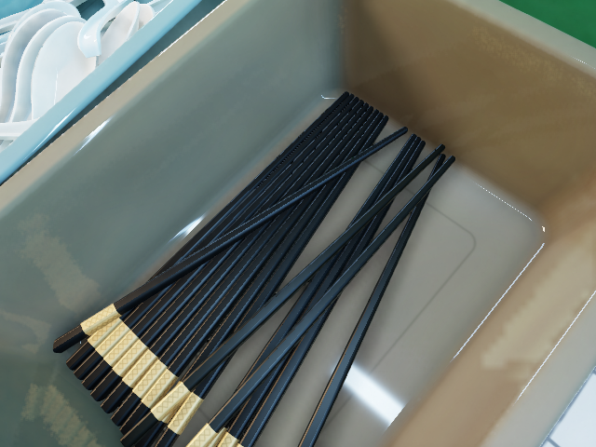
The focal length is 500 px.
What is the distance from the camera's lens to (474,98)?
26.6 cm

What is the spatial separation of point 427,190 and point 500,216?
0.142ft

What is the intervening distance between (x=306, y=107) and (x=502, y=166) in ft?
0.417

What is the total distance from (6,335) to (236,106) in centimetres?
16.8

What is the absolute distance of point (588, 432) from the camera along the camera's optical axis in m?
0.239

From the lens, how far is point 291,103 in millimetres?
316

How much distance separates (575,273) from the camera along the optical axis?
205mm

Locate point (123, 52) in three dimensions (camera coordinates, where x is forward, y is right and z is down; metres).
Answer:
(0.250, -0.088, -0.086)

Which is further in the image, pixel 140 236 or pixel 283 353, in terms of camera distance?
pixel 140 236

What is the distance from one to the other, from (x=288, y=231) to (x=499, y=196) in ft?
0.409

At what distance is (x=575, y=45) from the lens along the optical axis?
0.729ft

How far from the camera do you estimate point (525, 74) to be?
0.238m

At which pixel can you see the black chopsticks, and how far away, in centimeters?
[244, 332], 26.2 centimeters

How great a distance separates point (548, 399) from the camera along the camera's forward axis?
0.164m

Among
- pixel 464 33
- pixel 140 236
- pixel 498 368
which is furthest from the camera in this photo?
pixel 140 236

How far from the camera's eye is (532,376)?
0.169 m

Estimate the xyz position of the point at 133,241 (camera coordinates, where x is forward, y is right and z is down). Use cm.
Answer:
(28.1, -9.3, 1.0)

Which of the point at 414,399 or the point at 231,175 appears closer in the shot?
the point at 414,399

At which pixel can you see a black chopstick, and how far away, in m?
(232, 439), 0.246 m
